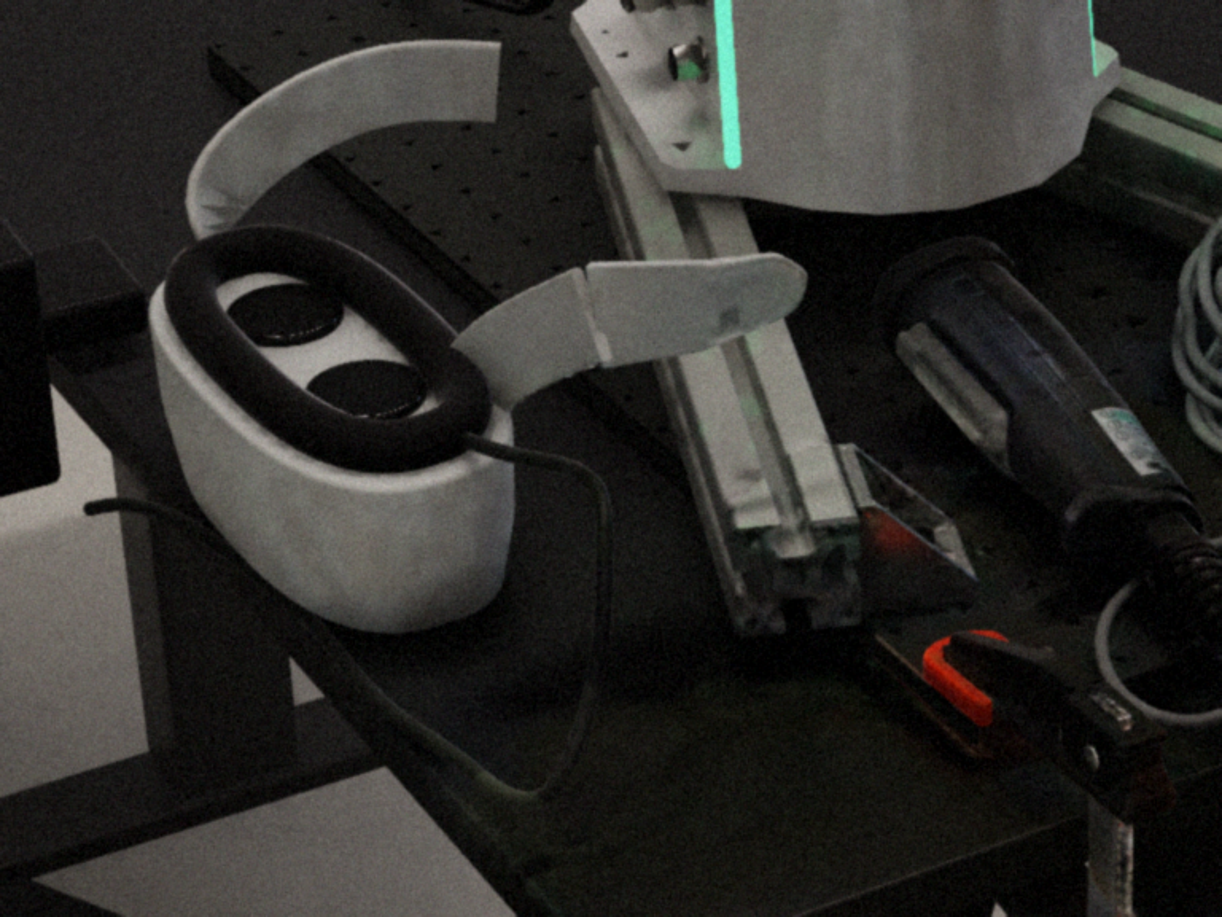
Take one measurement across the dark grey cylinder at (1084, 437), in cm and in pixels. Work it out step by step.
True size ≈ 4.3 cm
Endpoints: (1027, 490), (1124, 402)
Size in pixels = √((1124 - 1027)² + (490 - 402)²) = 131 px
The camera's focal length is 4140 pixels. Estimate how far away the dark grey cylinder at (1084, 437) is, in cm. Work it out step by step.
Distance = focal length · true size / size in pixels = 4140 · 4.3 / 131 = 135.9 cm
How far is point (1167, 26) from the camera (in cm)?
171.3
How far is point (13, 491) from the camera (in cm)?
150.6
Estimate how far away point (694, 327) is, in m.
1.264
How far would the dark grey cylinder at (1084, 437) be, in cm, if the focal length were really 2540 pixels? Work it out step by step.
Distance = focal length · true size / size in pixels = 2540 · 4.3 / 131 = 83.4 cm
